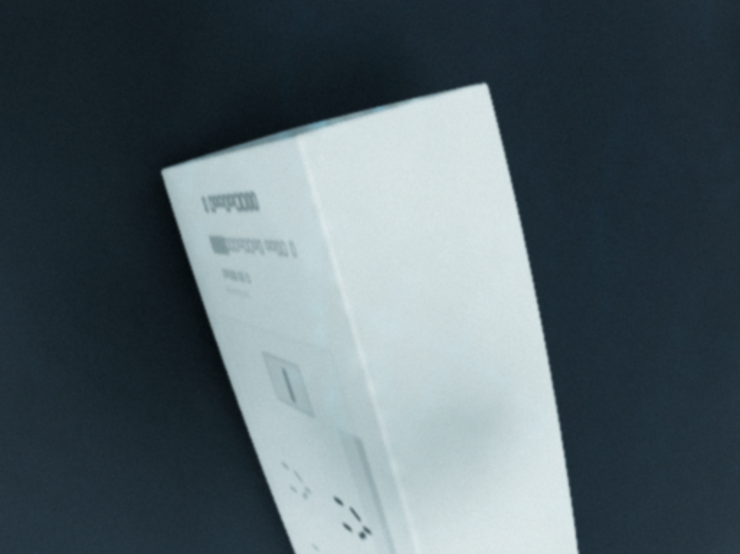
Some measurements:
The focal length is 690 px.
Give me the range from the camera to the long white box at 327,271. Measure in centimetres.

16.2 cm

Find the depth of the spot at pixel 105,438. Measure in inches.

9.4 in

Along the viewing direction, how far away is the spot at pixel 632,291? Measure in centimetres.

40.0 cm

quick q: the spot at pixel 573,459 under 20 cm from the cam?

No

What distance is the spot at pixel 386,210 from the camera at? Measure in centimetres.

16.5 cm

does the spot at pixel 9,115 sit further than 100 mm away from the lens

Yes

